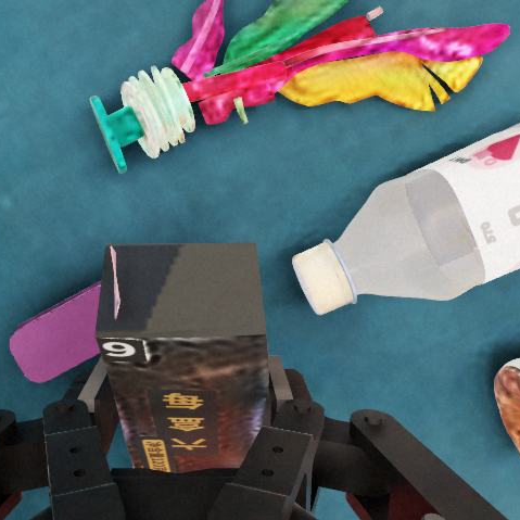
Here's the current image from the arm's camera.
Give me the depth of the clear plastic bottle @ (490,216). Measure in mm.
226
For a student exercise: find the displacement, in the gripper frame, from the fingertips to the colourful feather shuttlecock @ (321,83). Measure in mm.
64 to the right, 116 up, 109 forward
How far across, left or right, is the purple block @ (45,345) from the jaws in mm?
74 to the left
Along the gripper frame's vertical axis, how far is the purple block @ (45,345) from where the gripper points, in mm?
11 down
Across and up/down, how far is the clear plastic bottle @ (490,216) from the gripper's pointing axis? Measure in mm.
128 to the right, 54 up
